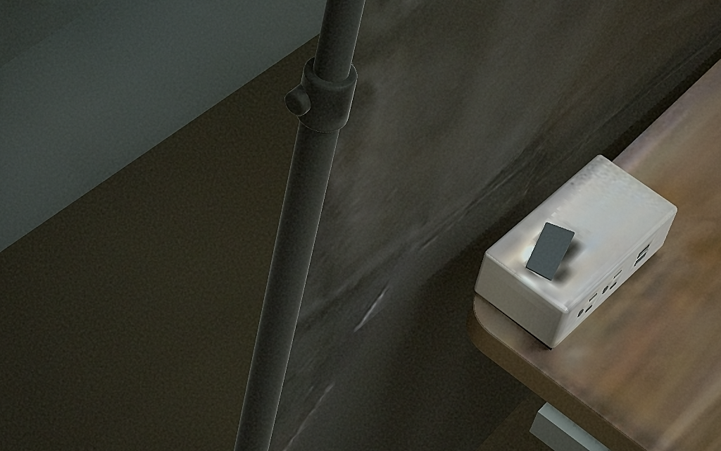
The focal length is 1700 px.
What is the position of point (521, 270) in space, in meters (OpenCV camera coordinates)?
(0.109, 0.031, 1.151)

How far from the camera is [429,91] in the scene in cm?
102.1

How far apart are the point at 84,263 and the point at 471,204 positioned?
44.78 inches

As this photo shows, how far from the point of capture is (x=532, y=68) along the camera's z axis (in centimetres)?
112.7

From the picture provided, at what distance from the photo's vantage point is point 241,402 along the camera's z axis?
214.7cm

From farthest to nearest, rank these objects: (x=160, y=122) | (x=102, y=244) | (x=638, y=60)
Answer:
(x=160, y=122) > (x=102, y=244) > (x=638, y=60)

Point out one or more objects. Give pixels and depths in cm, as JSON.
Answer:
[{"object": "white box", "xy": [541, 252], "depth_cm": 116.2}]

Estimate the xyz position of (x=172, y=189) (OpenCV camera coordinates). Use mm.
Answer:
(-260, -49, 2353)

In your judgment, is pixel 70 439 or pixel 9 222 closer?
pixel 70 439

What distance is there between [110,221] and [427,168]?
126.6 centimetres

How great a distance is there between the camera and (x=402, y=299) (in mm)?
1212

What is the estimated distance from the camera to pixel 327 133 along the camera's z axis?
90.2 centimetres

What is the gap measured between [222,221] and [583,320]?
120.1cm

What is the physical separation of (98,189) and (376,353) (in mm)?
1164

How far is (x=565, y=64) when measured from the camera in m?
1.172

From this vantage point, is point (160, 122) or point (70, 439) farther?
point (160, 122)

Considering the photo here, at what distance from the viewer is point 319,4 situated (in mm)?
2652

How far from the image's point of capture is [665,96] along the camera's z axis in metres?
1.423
